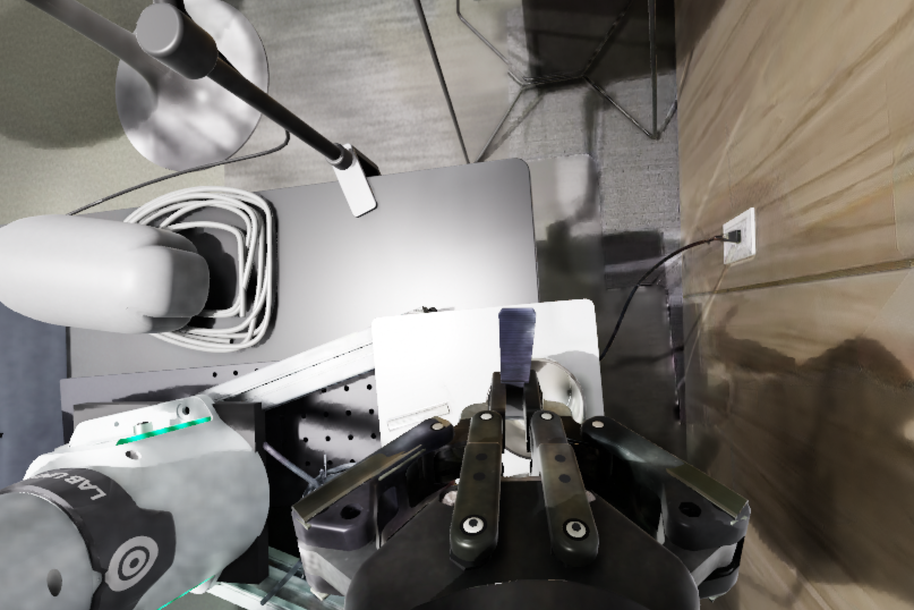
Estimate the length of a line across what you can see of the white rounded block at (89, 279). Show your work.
True size: about 10.5 cm
Endpoints: (84, 328), (97, 218)
Apparent size = sqrt((97 - 84)^2 + (328 - 218)^2) = 111 px
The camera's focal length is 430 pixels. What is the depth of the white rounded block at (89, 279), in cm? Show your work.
Distance from the camera = focal length * true size / apparent size = 430 * 10.5 / 111 = 40.7 cm
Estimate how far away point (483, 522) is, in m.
0.108
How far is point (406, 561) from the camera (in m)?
0.107
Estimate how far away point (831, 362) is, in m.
0.543
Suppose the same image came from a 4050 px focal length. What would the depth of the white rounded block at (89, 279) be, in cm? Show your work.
Distance from the camera = focal length * true size / apparent size = 4050 * 10.5 / 111 = 383.1 cm
